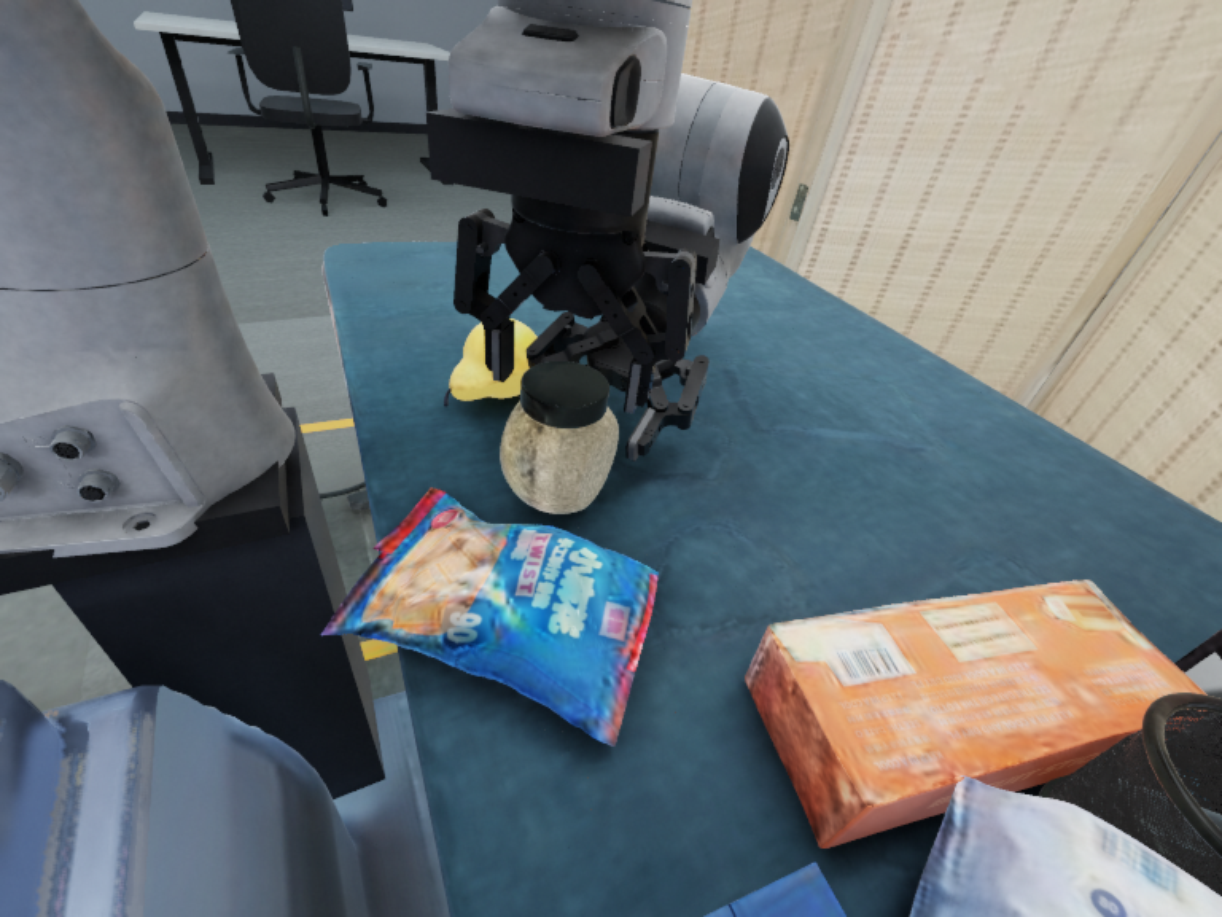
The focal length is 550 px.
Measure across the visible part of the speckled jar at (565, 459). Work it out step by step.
True size ≈ 8.7 cm
Edges: (499, 455), (612, 463)
Size in pixels = √((612 - 499)² + (463 - 455)²) = 113 px
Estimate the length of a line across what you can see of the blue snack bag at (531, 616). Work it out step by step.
True size ≈ 17.0 cm
Edges: (378, 557), (638, 657)
Size in pixels = √((638 - 378)² + (657 - 557)²) = 279 px
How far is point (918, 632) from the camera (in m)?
0.302
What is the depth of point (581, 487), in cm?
38.6
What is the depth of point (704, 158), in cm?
43.9
